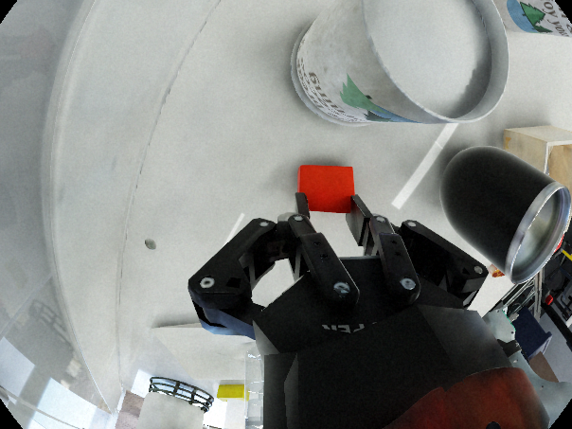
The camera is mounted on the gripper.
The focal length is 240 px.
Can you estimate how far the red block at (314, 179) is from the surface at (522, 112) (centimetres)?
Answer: 26.6 cm
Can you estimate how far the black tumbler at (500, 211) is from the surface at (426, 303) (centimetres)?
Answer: 9.9 cm
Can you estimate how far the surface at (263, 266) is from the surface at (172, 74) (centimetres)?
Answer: 16.1 cm
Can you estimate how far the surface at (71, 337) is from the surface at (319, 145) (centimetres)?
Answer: 32.6 cm
